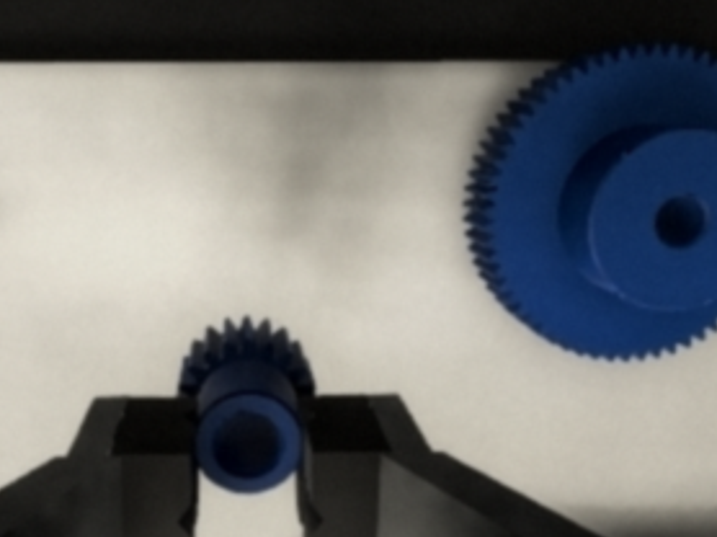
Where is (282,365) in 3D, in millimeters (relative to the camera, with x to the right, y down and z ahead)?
(-13, 14, 94)

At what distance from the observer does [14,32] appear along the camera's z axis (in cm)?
10.6

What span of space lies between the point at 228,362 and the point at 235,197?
0.132 ft

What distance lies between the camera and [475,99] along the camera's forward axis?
12.5 centimetres

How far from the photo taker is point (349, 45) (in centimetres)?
12.2

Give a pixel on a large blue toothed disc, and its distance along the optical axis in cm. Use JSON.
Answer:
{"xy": [589, 220], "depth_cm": 11.6}

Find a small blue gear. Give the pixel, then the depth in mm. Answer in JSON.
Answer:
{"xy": [243, 432], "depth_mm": 97}

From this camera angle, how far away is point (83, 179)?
0.111 meters

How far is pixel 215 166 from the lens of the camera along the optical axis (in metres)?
0.117

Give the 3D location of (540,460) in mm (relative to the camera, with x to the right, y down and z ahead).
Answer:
(37, 41, 153)

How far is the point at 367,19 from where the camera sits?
0.399 feet

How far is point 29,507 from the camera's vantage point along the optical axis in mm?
58

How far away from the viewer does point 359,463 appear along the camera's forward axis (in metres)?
0.076
